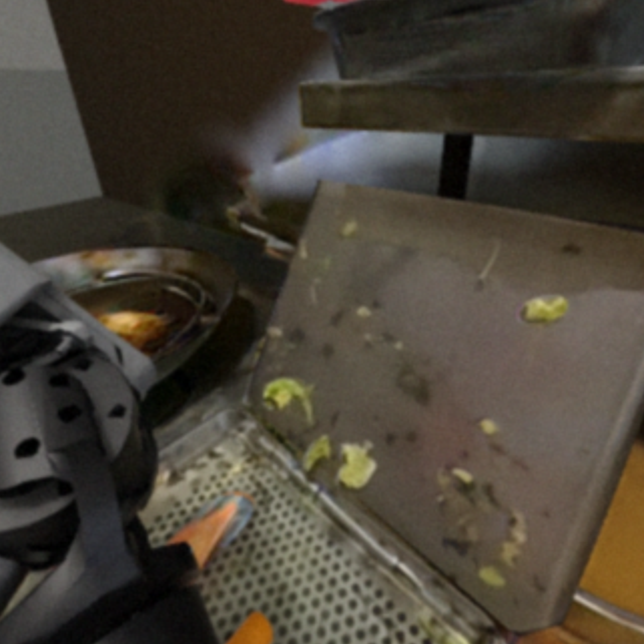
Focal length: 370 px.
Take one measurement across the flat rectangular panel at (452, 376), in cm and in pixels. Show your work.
Actual size ≈ 28.8 cm
Edges: (275, 310), (633, 444)
Size in pixels = √((633 − 275)² + (444 − 310)²) = 382 px
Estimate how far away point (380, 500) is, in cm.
29.1
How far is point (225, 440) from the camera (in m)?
0.391
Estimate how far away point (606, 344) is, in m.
0.220
